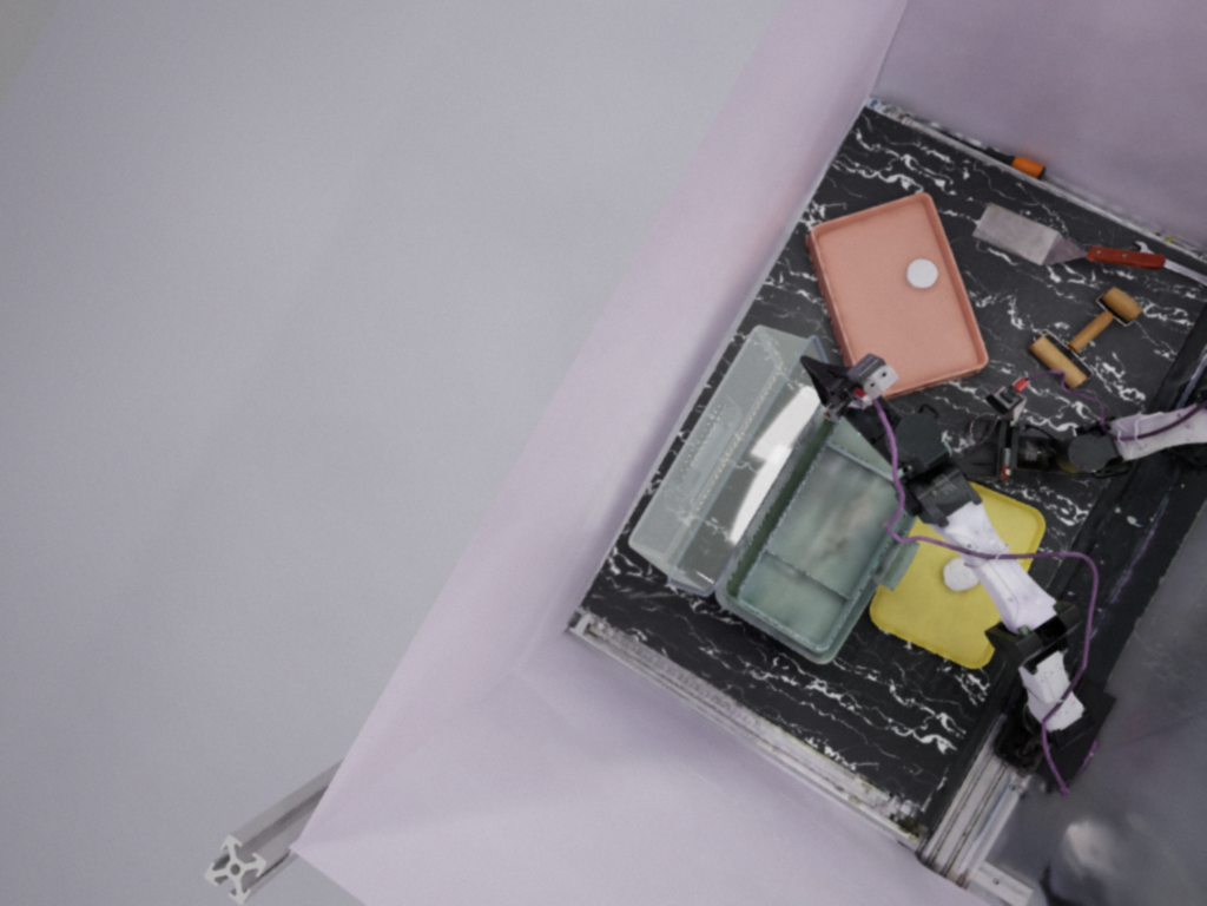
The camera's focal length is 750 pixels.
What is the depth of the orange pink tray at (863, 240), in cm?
141.2
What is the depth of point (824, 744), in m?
1.357
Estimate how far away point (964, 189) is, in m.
1.418
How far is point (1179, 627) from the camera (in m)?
1.306
